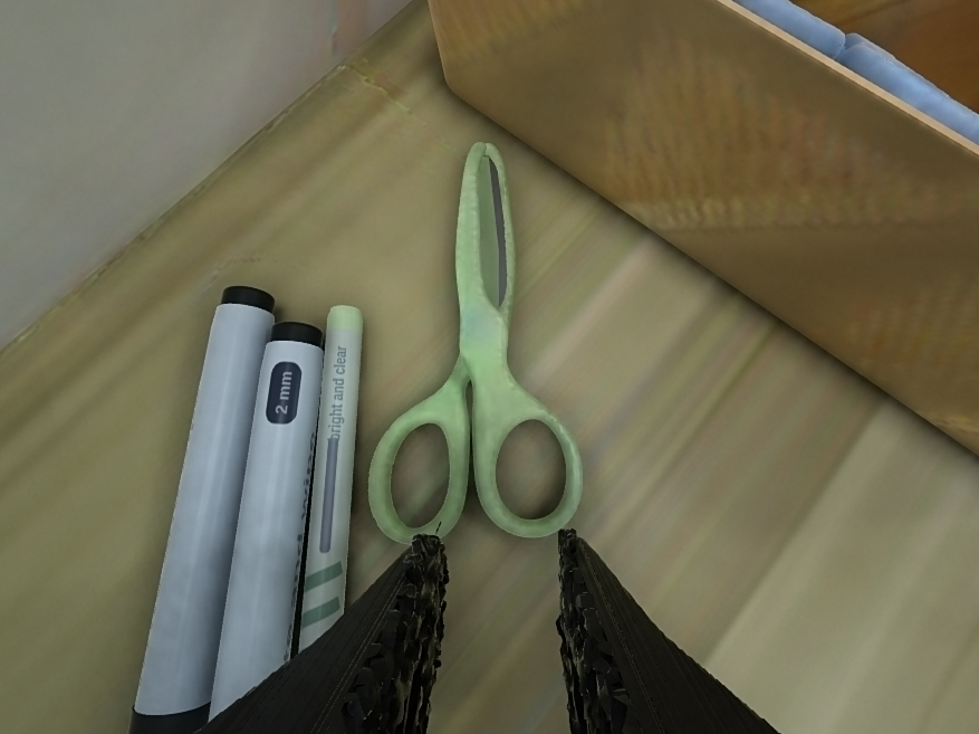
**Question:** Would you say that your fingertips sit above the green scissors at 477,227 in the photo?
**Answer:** no

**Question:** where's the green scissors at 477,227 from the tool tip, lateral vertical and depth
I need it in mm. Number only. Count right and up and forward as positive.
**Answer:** [-9, 50, 90]

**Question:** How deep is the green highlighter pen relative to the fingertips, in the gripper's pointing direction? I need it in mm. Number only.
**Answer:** 28

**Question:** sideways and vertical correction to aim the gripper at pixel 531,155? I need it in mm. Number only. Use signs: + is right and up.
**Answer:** [9, 71]

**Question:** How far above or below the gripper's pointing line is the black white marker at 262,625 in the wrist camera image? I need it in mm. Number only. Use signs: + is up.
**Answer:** -35

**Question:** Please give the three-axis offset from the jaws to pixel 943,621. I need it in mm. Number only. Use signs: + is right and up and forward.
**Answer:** [121, -47, 25]

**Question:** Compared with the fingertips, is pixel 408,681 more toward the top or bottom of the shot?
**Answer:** bottom

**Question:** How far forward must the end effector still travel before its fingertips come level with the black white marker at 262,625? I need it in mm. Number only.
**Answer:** 15

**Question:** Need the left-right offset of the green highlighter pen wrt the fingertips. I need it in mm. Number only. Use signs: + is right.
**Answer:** -47

